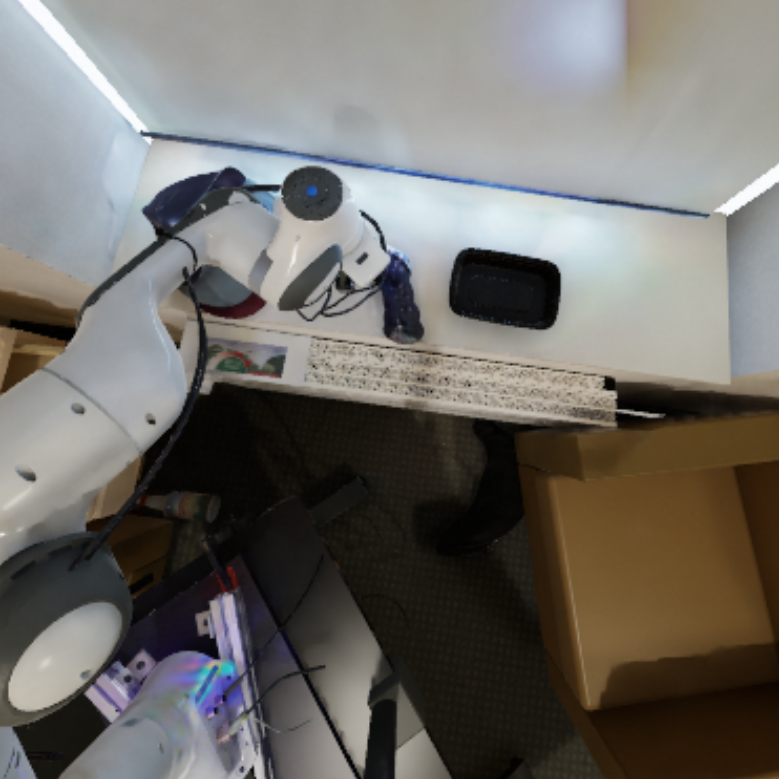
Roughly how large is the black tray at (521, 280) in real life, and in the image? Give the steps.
True size: about 22.8 cm
Opposite edges: (449, 279), (560, 297)
Size in pixels = sqrt((560 - 449)^2 + (297 - 279)^2) = 112 px
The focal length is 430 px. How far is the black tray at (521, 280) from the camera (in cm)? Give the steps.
Depth = focal length * true size / size in pixels = 430 * 22.8 / 112 = 87.5 cm
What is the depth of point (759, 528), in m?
1.130
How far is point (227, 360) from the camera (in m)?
1.033
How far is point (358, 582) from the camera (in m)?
1.494
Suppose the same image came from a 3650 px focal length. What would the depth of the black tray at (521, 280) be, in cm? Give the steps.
Depth = focal length * true size / size in pixels = 3650 * 22.8 / 112 = 743.0 cm
